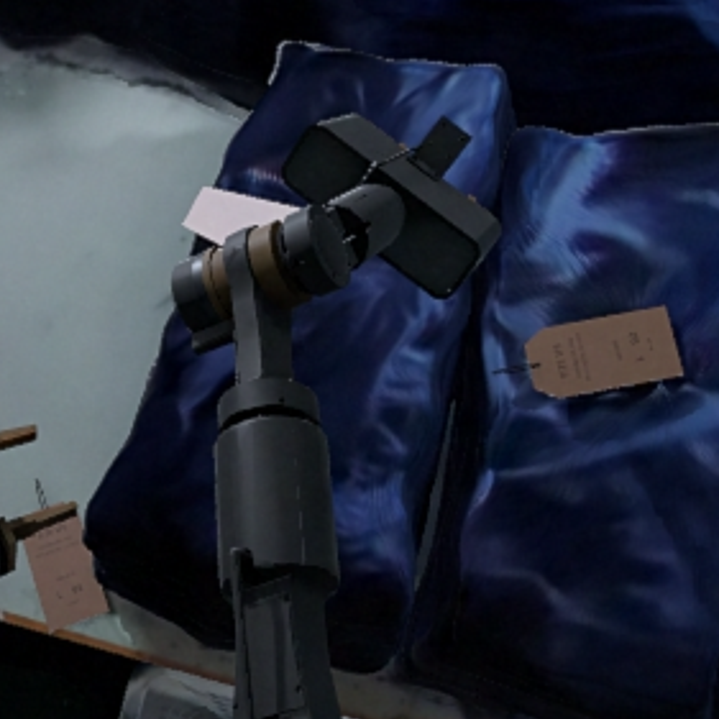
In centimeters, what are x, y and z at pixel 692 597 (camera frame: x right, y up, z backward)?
(25.9, -18.6, -102.9)

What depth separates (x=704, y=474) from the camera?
104.8 centimetres

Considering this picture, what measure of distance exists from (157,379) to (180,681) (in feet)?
2.225

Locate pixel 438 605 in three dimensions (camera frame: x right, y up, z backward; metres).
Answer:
(0.066, -0.206, -1.093)

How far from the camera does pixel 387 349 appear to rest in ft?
3.578

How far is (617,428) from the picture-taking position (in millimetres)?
1068

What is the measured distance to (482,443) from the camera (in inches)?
43.17

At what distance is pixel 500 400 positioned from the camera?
1.095 metres

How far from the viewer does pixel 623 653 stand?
100.7 cm

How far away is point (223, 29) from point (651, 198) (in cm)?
48.6

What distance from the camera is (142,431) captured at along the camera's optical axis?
1098mm

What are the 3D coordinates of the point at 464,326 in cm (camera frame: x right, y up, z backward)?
(8.7, 2.7, -110.8)

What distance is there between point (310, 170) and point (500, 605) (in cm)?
38.4

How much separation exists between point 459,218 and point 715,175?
33.6 centimetres

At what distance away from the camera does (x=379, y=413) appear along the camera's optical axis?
107.2 cm

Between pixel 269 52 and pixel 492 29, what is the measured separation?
0.224 metres

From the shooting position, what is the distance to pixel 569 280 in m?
1.104
